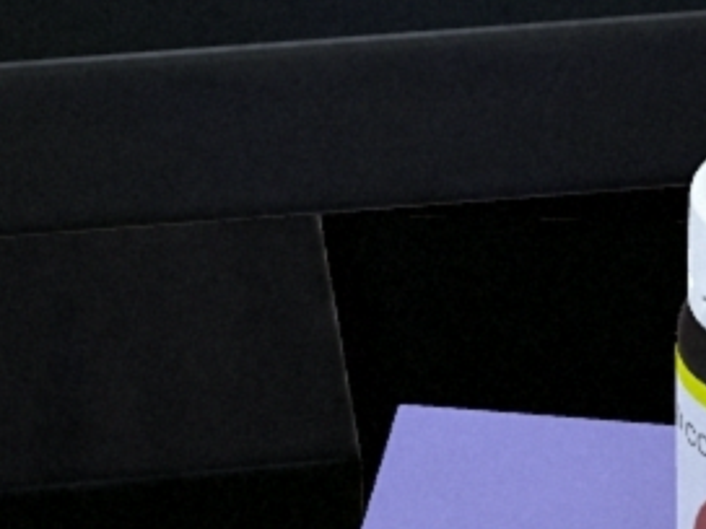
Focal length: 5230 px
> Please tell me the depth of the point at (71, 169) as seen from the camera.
63.3 centimetres.
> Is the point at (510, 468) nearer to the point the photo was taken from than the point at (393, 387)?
Yes.
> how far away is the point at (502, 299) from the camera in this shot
109.2 centimetres.
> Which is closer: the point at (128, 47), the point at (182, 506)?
The point at (128, 47).
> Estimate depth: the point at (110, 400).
105.1 centimetres.
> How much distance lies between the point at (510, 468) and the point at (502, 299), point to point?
47.6 centimetres.
